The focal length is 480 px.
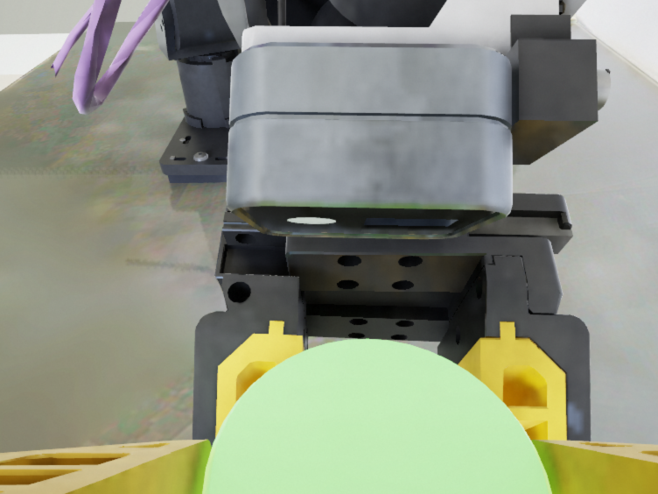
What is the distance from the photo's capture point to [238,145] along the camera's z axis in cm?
6.7

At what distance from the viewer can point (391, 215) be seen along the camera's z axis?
0.08 m

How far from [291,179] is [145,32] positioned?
162 mm

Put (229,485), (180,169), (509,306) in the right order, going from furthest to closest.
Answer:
(180,169) > (509,306) > (229,485)

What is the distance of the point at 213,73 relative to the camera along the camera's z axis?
0.42 metres

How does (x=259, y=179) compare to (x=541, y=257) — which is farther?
(x=541, y=257)

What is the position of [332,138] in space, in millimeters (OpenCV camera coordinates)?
(0, -15, 65)

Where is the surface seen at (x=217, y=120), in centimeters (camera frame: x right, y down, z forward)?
(-10.4, -11.8, 44.7)

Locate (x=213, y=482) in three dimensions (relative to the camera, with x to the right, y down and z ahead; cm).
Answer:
(-1.5, 3.0, 6.2)

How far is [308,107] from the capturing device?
2.56 inches

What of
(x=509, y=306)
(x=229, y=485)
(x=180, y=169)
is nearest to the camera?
(x=229, y=485)

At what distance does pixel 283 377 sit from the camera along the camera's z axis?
7.5 cm

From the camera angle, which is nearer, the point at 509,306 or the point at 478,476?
the point at 478,476

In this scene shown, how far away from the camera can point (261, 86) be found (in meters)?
0.07

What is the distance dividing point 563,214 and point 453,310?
4.3cm

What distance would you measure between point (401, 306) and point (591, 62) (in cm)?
10.5

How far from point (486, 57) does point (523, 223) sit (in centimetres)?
7.8

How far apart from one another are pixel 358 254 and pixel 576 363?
0.06m

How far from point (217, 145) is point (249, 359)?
337mm

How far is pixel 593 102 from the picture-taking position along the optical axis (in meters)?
0.07

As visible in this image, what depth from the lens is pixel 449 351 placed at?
15.6 centimetres

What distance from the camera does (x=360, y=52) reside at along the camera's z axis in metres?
0.07
